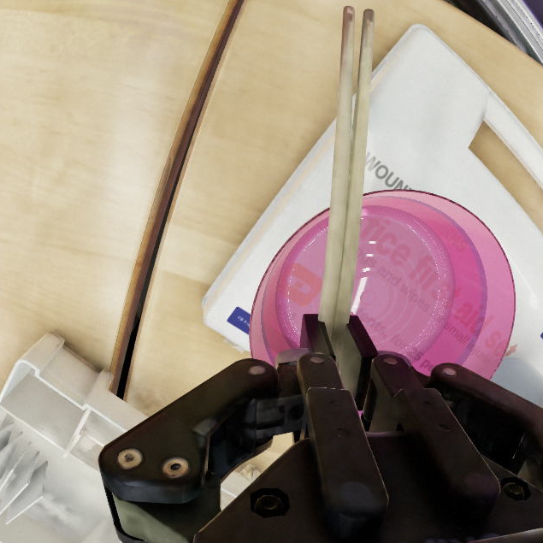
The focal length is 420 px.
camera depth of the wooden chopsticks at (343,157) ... 14 centimeters
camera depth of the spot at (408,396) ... 10 centimeters
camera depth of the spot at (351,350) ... 15 centimeters
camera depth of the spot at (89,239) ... 22 centimeters
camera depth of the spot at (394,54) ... 20 centimeters
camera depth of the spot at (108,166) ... 21 centimeters
